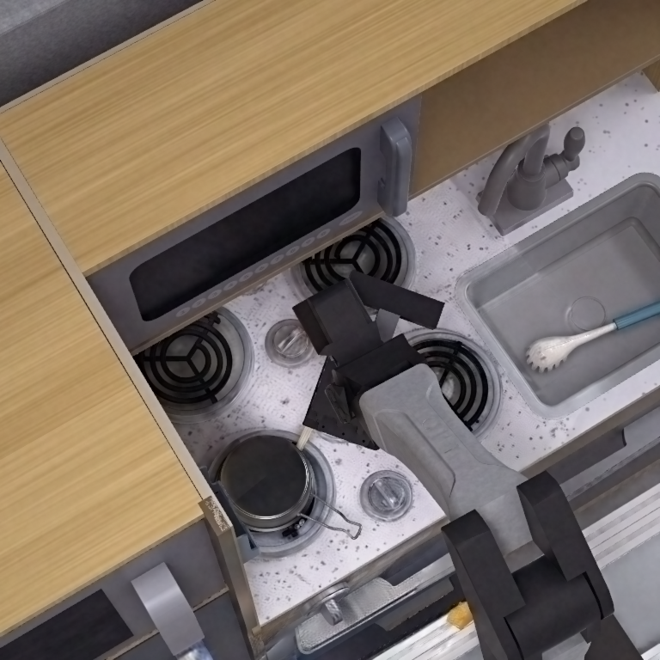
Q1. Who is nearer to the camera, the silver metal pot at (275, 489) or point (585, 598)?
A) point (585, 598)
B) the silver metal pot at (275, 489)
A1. A

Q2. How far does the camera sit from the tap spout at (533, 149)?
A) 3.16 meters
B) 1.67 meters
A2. B

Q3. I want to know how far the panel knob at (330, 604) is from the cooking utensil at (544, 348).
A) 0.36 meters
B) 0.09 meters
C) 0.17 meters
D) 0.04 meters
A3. A

